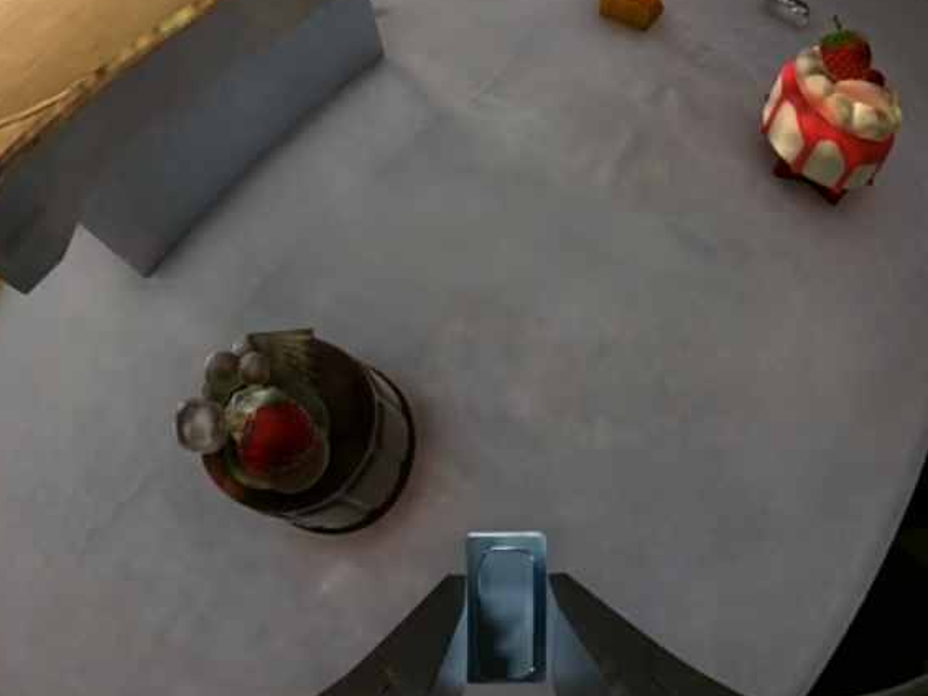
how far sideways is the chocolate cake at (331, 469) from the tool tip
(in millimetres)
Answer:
42 millimetres left to line up with the chocolate cake at (331, 469).
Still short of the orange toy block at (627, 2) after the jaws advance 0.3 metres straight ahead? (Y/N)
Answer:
N
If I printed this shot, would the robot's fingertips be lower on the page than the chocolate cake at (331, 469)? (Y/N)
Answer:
Y.
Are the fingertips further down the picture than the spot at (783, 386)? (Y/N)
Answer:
Y.
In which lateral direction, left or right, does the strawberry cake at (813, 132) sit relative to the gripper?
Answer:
Right, that's it.
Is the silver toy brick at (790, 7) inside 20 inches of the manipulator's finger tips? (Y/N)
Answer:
Y
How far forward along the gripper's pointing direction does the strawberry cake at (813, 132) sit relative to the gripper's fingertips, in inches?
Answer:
4.0 inches ahead.
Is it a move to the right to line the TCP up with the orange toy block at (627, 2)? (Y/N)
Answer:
Y
